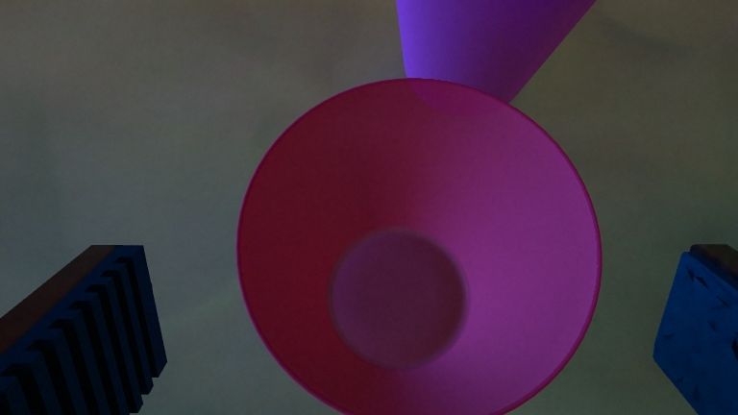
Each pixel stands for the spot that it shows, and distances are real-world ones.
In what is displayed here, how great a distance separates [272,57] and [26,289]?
5.34 inches

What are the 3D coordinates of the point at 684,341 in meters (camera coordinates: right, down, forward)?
(0.051, 0.022, 0.077)

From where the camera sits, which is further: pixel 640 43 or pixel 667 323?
pixel 640 43

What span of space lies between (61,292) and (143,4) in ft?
0.667

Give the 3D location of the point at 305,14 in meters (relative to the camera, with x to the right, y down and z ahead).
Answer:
(-0.030, -0.090, 0.221)

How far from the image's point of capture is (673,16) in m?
0.220

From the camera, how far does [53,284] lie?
6.6 centimetres

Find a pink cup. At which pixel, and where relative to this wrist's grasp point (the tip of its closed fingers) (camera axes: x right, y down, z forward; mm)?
(463,277), offset (29, 9, 96)

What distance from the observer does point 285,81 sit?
20.9 centimetres

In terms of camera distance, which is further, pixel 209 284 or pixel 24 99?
pixel 24 99

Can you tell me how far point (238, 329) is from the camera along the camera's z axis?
0.173 meters

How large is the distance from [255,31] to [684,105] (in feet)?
0.634

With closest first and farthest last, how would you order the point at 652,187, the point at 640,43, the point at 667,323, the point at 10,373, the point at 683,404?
the point at 10,373 → the point at 667,323 → the point at 683,404 → the point at 652,187 → the point at 640,43

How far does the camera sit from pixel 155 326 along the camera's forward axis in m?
0.082

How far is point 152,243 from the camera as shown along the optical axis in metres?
0.184

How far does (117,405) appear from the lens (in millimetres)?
70

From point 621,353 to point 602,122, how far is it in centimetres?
9.5

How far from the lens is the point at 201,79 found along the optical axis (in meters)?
0.210
